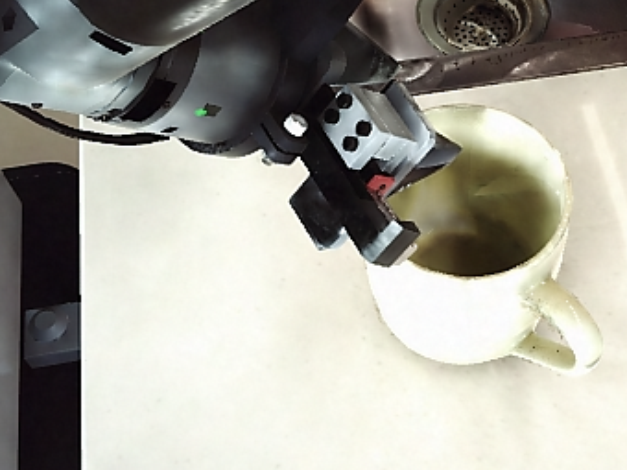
The point at (x=70, y=262) is farther from the camera than the point at (x=273, y=21) by 96.1 cm.
The point at (x=48, y=411) is at a depth of 118.6 cm.
The point at (x=550, y=260) sits 39.7 cm from the camera.
